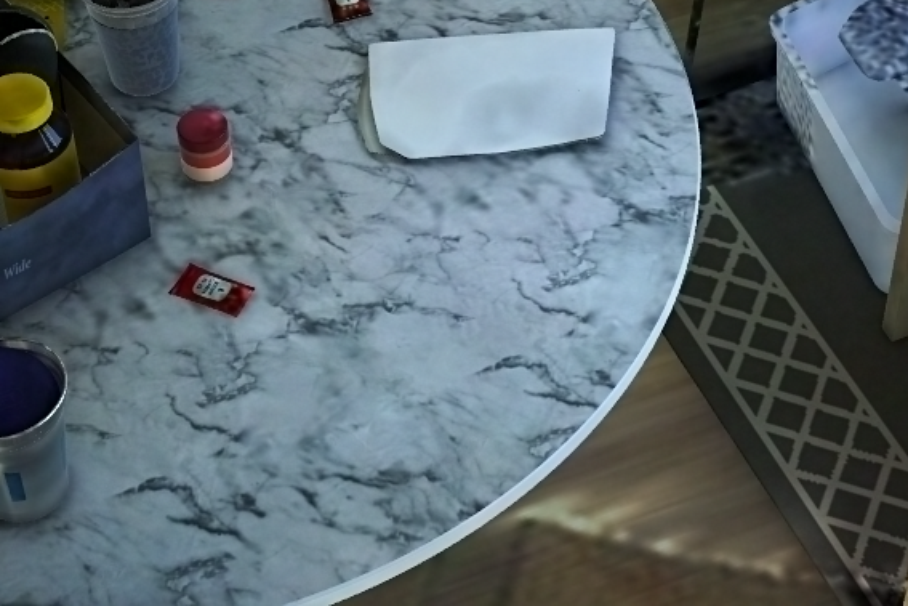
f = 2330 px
[request] What's the real length of the white paper at (511,82), longest dimension, in feet? Tell me briefly.
[reply] From one end to the other, the white paper at (511,82) is roughly 0.7 feet.
[request] how long is the small jar at (202,148) actually, not in the image
(in feet) Tell me briefly.
[reply] Lengthwise, the small jar at (202,148) comes in at around 0.2 feet.
